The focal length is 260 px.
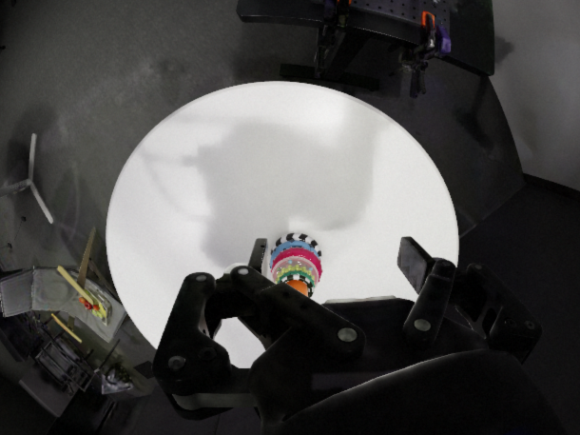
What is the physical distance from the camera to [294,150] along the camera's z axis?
1.520ft

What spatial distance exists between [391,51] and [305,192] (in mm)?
479

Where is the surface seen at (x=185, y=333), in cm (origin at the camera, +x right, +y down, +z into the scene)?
(-3.4, 3.7, 7.2)

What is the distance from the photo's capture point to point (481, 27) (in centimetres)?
36.6

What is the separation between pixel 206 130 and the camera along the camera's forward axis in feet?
1.490

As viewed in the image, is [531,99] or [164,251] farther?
[531,99]

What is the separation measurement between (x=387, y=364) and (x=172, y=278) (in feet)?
1.952

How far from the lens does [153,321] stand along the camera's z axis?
0.611 metres

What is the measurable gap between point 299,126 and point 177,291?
1.558ft

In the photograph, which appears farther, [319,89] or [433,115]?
[433,115]

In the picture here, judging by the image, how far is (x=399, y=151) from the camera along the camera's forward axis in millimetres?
456

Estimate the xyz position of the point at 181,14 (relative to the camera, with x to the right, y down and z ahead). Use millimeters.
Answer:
(-722, -1343, 1216)

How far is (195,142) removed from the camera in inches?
18.16

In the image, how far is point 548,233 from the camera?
40.20 inches

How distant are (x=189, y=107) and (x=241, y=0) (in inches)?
9.99

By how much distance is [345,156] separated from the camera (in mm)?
464

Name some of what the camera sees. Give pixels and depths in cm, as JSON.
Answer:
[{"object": "clear ring", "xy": [310, 266], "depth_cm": 42.6}]
